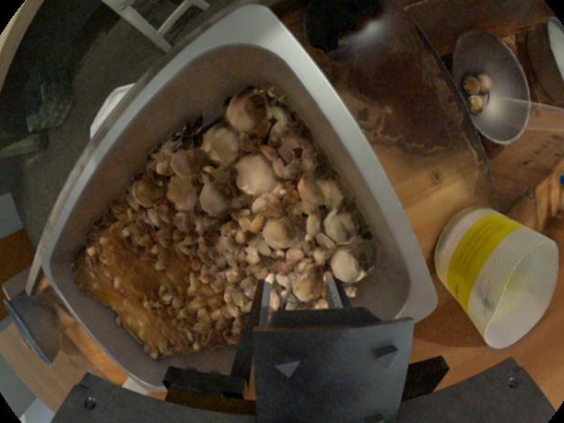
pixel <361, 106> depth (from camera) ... 27 cm
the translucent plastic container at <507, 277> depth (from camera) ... 15 cm
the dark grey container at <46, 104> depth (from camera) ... 87 cm
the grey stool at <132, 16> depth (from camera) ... 63 cm
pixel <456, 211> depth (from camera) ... 29 cm
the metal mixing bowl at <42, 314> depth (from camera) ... 36 cm
